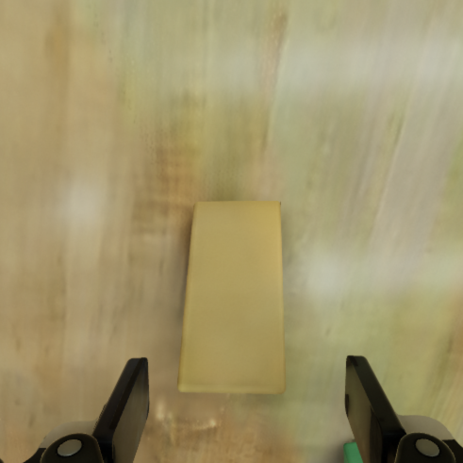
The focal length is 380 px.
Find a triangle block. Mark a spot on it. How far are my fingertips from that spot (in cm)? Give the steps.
Where the fingertips would meet: pixel (246, 370), depth ≈ 14.1 cm
Triangle block: pixel (227, 313), depth ≈ 13.9 cm
Ahead = object depth − fingertip depth = 13.9 − 14.1 = -0.2 cm
Right of the fingertips ≈ -0.7 cm
Down from the fingertips ≈ -2.1 cm
Straight-line distance = √(ahead² + right² + down²) = √((-0.2)² + (-0.7)² + (-2.1)²) = 2.2 cm
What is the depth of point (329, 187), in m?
0.16
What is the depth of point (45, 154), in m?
0.15
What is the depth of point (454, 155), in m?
0.16
